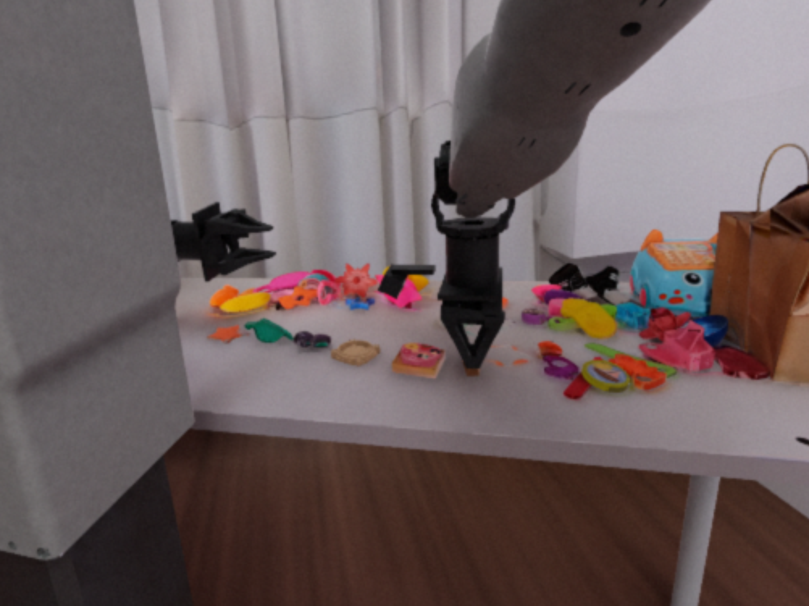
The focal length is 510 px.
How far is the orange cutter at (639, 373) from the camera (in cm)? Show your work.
Actual size ≈ 5.8 cm
Edge pixels: (613, 358), (660, 385)
Apparent size = √((660 - 613)² + (385 - 358)²) = 54 px
Depth = focal length · actual size / apparent size = 510 · 5.8 / 54 = 54.8 cm
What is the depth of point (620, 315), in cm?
72.3
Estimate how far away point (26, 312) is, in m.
0.272
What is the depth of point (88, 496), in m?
0.328
